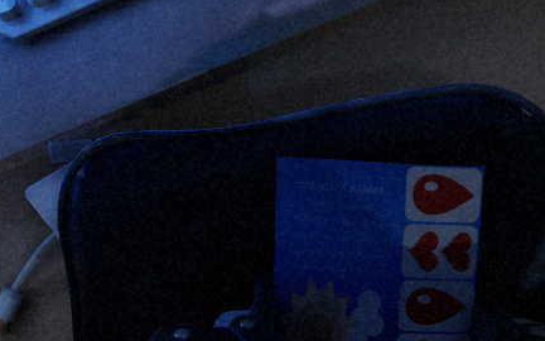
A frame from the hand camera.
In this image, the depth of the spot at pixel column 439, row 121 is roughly 17.8 centimeters.
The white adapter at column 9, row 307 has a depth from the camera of 21.7 centimeters.
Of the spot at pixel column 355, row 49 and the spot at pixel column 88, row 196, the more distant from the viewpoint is the spot at pixel column 355, row 49.
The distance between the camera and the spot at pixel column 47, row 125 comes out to 21.8 centimeters.
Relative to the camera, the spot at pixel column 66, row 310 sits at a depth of 22.3 centimeters.
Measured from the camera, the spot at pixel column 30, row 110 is 21.9 centimeters away.
